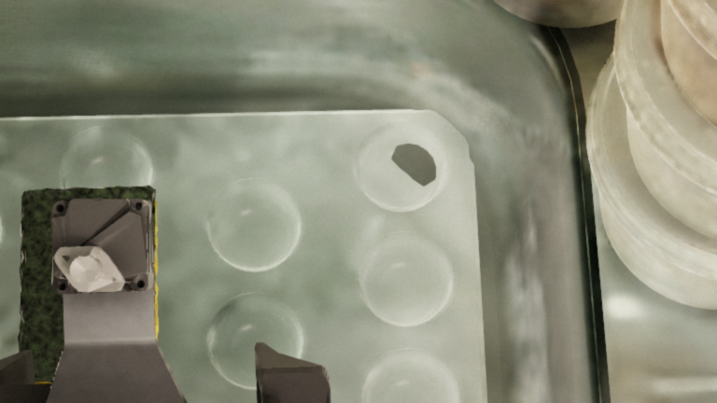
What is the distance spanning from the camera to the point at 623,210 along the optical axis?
75.1 centimetres

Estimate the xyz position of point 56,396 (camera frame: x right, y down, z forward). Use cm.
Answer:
(-8.4, 5.4, 57.0)

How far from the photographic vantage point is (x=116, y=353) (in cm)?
56.5

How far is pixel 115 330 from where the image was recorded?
22.21 inches

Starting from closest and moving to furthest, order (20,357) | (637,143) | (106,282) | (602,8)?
(106,282) → (20,357) → (637,143) → (602,8)

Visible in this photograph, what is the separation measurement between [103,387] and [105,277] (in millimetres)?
42

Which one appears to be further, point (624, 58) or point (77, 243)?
point (624, 58)

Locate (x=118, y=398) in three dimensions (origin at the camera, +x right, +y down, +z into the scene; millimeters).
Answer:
(-67, 55, 571)

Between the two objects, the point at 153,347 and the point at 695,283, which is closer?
the point at 153,347

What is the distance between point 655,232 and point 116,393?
0.250 metres

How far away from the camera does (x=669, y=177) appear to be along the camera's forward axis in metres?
0.714

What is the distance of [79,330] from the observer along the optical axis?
56.4 centimetres

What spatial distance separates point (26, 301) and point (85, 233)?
1.246 ft

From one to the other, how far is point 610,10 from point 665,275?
0.409 ft

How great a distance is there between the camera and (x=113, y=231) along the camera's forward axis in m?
0.545

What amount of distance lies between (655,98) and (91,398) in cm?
22.9

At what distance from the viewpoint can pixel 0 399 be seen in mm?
598

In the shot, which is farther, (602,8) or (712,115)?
(602,8)

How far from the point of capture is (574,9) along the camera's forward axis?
0.838m

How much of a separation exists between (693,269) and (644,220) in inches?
1.01

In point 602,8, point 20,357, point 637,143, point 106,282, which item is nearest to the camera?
point 106,282

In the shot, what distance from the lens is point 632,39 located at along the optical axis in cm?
69.4

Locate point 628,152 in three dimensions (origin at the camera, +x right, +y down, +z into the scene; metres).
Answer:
(0.100, -0.018, 0.758)
